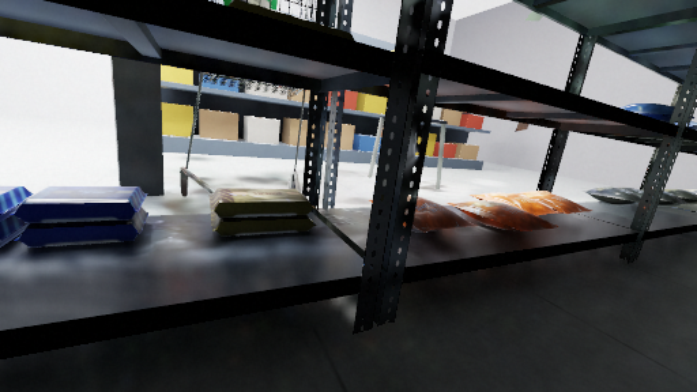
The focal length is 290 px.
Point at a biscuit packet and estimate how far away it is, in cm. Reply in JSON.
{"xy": [252, 206], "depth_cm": 60.3}
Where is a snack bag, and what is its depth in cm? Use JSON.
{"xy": [602, 193], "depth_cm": 157.3}
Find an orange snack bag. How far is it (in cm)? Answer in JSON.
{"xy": [507, 221], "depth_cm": 80.2}
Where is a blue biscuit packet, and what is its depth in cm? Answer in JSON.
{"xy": [98, 232], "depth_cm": 49.7}
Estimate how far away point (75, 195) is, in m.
0.503
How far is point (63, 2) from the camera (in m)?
0.266
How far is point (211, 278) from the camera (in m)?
0.450
